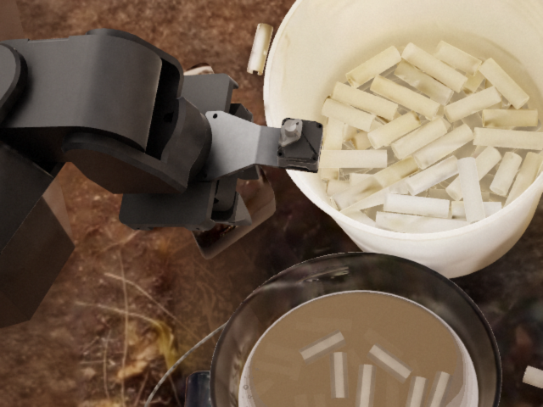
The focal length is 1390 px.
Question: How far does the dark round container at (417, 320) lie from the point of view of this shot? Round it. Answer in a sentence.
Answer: The scene depth at the dark round container at (417, 320) is 4 feet.

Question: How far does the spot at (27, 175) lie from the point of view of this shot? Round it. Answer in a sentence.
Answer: The scene depth at the spot at (27, 175) is 3 feet.

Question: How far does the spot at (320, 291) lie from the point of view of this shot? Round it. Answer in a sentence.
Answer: The scene depth at the spot at (320, 291) is 4 feet.

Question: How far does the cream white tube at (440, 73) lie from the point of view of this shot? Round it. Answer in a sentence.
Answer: The scene depth at the cream white tube at (440, 73) is 4 feet.

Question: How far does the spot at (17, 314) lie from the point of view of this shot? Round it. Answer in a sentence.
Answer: The scene depth at the spot at (17, 314) is 4 feet.

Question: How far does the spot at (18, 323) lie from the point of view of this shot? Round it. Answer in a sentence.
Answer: The scene depth at the spot at (18, 323) is 5 feet.

